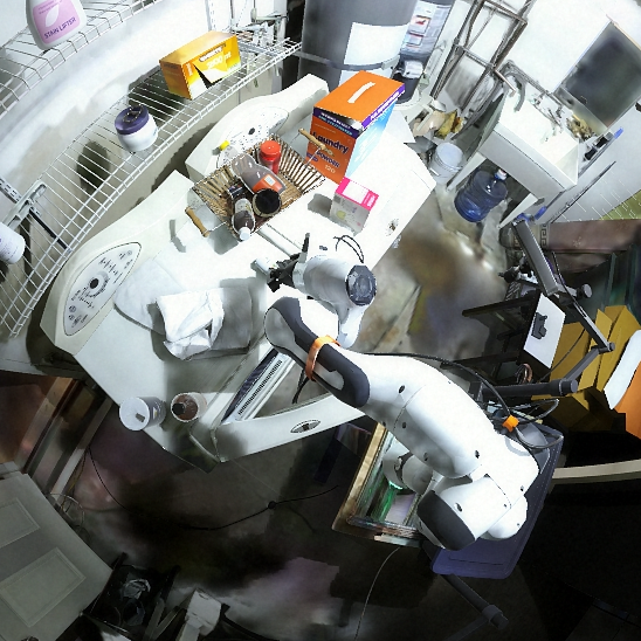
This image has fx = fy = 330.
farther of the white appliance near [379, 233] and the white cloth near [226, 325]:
The white appliance
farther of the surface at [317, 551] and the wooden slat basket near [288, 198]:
The surface at [317, 551]
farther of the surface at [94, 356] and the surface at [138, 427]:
The surface at [94, 356]
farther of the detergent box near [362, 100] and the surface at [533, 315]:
The surface at [533, 315]
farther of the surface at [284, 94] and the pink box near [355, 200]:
The surface at [284, 94]
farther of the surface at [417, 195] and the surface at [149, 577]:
The surface at [149, 577]
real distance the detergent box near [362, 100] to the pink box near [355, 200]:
31 cm
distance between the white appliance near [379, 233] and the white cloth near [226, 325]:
60 cm
